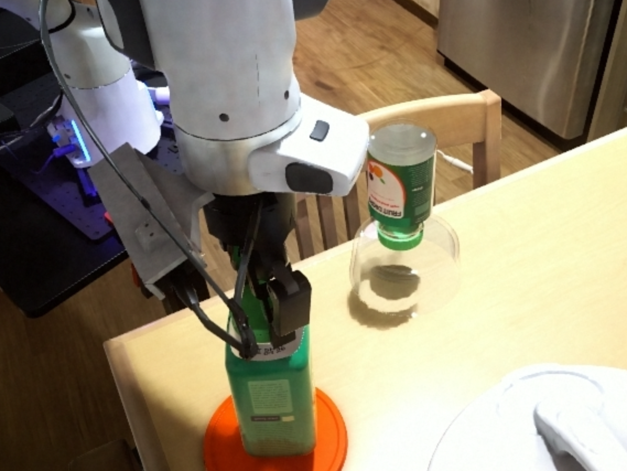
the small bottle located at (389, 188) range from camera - 76.1 cm
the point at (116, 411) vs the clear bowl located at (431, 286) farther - the point at (116, 411)
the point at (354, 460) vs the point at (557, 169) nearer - the point at (354, 460)
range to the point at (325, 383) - 79.0 cm
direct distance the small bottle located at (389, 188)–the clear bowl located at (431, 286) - 14.5 cm
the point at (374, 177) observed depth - 76.9 cm
